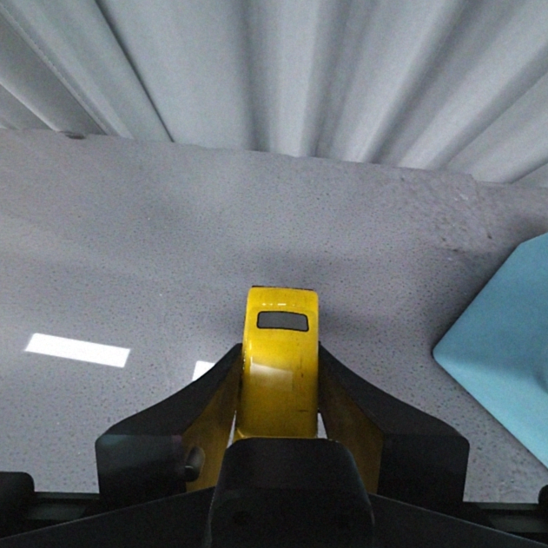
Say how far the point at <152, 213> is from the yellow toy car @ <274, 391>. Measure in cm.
29.2 cm
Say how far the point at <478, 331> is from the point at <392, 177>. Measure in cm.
23.4 cm
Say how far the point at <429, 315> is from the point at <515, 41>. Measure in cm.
27.3 cm
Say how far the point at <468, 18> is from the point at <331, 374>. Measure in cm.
37.8 cm
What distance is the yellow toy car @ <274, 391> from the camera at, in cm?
7.0 cm
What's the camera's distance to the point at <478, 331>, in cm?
16.2 cm
